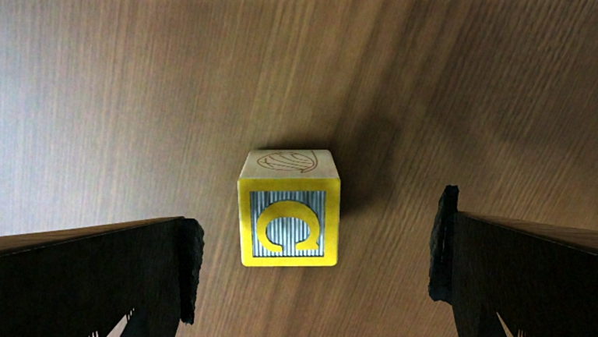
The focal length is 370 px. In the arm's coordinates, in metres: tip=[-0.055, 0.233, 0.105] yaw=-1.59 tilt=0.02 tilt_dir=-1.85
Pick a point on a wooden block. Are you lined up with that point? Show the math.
Wooden block: pixel (270, 183)
Where the gripper would land: (304, 218)
Offset right in the image ≈ -0.009 m
Offset up in the image ≈ 0.011 m
Image right, in the arm's axes = (cos(yaw), sin(yaw)) = (cos(-1.59), sin(-1.59)) = (-0.019, -1.000)
Image up, in the arm's axes = (-sin(yaw), cos(yaw)) = (1.000, -0.019)
Move = offset right × image right + offset up × image up = -0.009 × (-0.019, -1.000) + 0.011 × (1.000, -0.019) = (0.011, 0.009) m
Target = tip + move = (-0.055, 0.233) + (0.011, 0.009) = (-0.044, 0.242) m
Length of the move = √(0.011² + 0.009²) = 0.014 m
Lined up (within 0.02 m)? 0.014 < 0.02, so yes
